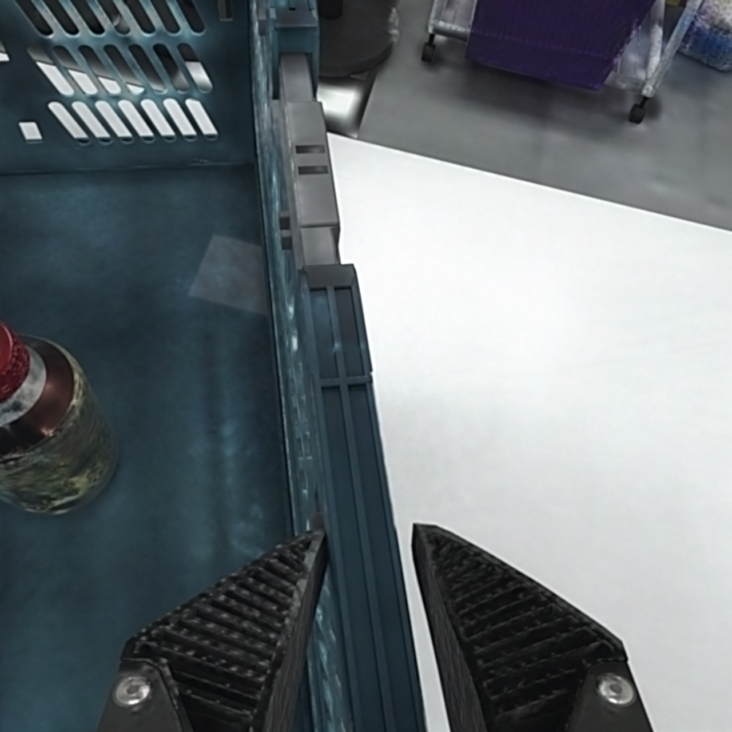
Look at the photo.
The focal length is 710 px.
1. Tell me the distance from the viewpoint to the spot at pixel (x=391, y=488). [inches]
Depth: 16.1 inches.
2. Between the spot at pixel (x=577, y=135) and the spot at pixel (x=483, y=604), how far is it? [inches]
roughly 65.7 inches
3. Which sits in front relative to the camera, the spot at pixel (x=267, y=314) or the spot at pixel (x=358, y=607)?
It's the spot at pixel (x=358, y=607).
